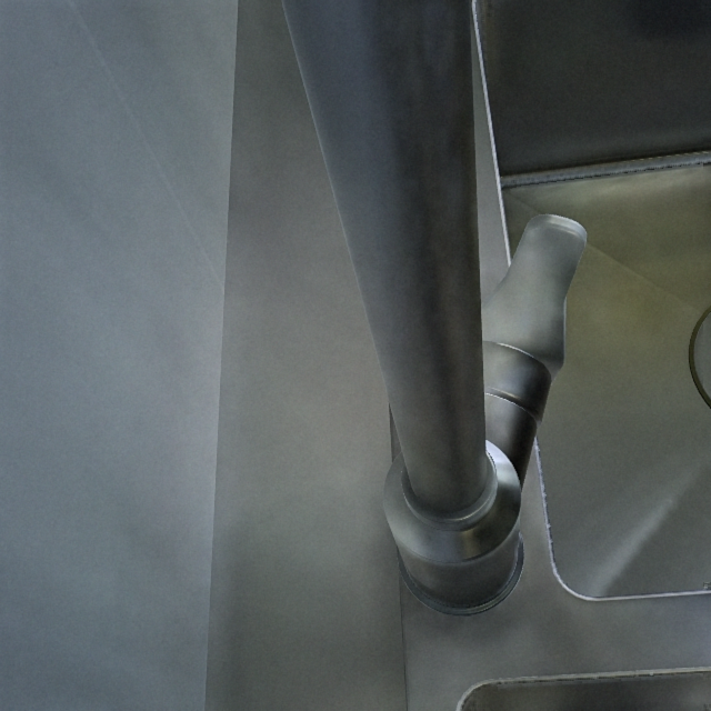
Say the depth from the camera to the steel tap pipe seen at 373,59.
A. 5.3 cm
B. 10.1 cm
B. 10.1 cm
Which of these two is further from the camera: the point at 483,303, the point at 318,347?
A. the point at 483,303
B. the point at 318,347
B. the point at 318,347
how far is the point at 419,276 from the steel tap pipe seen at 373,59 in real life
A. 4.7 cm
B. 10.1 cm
A. 4.7 cm
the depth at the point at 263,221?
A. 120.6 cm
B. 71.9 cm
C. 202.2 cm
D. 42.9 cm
D. 42.9 cm
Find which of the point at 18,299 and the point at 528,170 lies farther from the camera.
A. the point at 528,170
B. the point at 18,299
A. the point at 528,170
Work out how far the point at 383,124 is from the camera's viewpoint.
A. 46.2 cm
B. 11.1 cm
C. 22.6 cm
B. 11.1 cm
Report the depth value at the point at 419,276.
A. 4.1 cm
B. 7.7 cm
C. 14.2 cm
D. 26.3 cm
C. 14.2 cm
